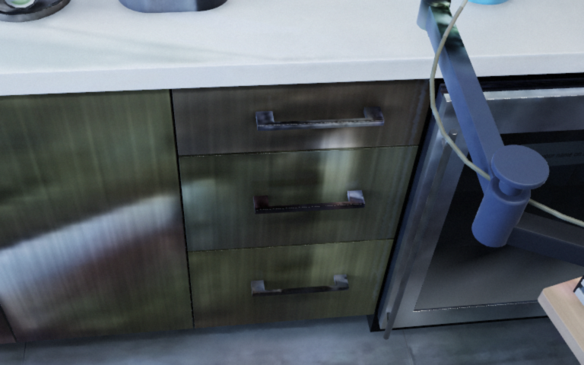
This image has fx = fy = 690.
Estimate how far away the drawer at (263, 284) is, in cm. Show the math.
Real span ~ 42.3 cm
Edge pixels: (191, 289), (383, 276)
Apparent span = sqrt((383 - 191)**2 + (289 - 276)**2) = 192 px
Depth = focal length * real span / apparent span = 690 * 42.3 / 192 = 152.0 cm
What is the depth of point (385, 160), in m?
1.25
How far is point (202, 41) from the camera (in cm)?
107.2
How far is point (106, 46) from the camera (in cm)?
105.1
